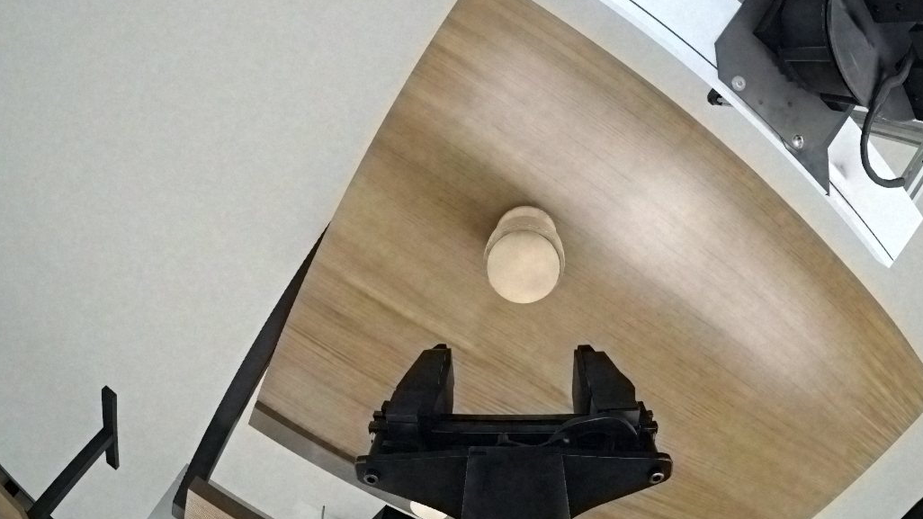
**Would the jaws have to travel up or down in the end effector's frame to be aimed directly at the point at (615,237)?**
Up.

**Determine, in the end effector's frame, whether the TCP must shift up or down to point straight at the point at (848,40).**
Up.

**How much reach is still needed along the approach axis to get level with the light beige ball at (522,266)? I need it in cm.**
Around 5.8 cm.

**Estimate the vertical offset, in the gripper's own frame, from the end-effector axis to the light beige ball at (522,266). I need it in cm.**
Up 2.5 cm.

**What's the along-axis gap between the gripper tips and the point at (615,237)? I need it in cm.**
Around 13.2 cm.

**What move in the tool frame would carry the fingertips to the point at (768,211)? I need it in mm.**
Right 187 mm; up 44 mm; forward 126 mm.

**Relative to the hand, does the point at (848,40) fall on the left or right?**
Right.

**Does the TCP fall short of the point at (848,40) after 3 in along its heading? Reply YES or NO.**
NO.

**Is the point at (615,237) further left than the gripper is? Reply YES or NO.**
NO.

